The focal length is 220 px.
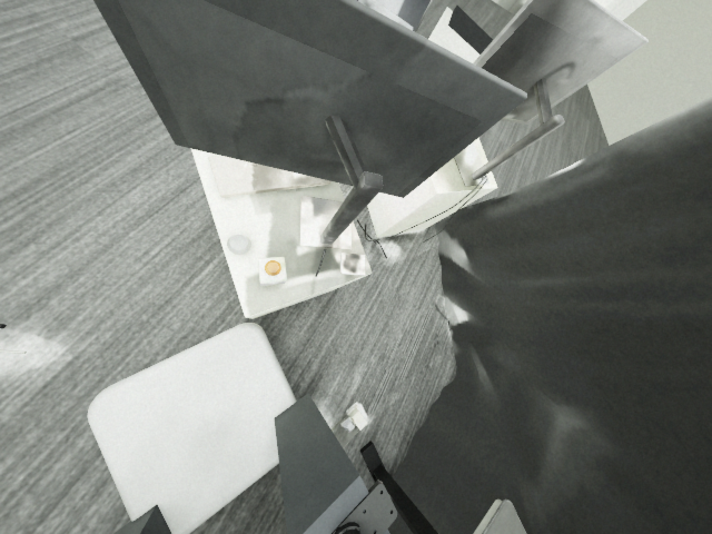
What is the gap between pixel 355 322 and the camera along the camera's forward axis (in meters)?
1.248

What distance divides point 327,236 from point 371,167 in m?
0.222

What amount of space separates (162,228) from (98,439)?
0.771m

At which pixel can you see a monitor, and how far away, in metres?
(334,94), 0.365 metres

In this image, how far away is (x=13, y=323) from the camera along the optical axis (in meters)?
0.781

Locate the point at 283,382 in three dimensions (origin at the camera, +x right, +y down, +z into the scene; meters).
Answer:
(-0.279, 0.440, 0.856)

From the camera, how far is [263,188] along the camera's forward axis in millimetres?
668

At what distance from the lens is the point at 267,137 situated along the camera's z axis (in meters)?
0.448

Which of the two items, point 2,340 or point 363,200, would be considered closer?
point 363,200

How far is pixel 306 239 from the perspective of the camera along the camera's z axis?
699 millimetres

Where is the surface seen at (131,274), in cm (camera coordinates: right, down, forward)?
(-93.1, 3.0, 93.0)

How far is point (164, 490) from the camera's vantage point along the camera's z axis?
67.3 centimetres

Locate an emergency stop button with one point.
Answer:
(268, 273)

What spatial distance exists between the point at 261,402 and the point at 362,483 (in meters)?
0.546

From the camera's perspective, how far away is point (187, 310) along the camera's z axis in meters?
0.973

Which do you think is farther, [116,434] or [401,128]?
[116,434]

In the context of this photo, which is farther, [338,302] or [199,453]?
[338,302]

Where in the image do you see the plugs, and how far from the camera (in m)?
[346, 433], 1.084 m

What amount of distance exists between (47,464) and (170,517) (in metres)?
0.486

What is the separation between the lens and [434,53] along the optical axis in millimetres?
317
